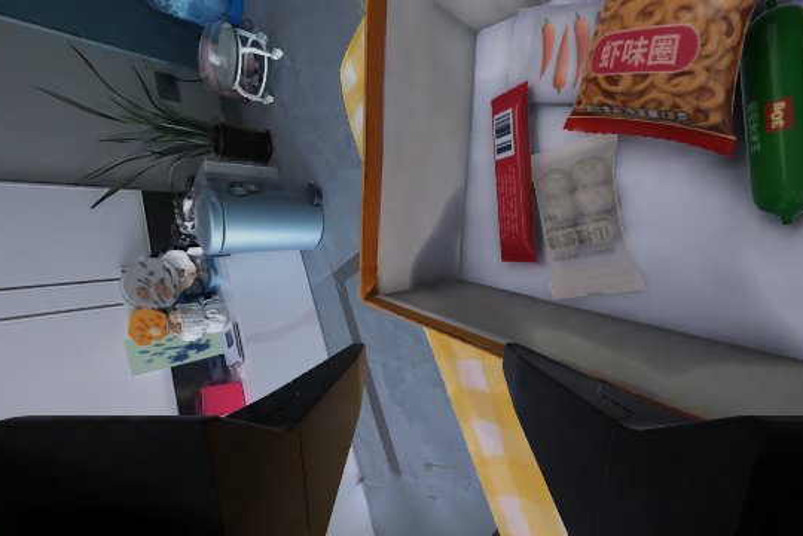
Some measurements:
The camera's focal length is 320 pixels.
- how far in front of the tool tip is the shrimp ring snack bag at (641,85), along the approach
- about 5.8 cm
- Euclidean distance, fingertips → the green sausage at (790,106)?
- about 17.7 cm
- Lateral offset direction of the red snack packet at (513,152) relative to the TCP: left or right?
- right
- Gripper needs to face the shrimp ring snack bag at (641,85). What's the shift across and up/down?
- right 9.4 cm, then up 10.0 cm
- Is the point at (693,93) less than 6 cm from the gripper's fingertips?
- no
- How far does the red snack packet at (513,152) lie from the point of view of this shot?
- about 22.3 cm
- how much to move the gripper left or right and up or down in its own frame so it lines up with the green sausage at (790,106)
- right 14.7 cm, then up 8.9 cm
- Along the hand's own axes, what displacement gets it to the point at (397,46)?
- left 1.6 cm, then up 14.4 cm, then forward 13.2 cm
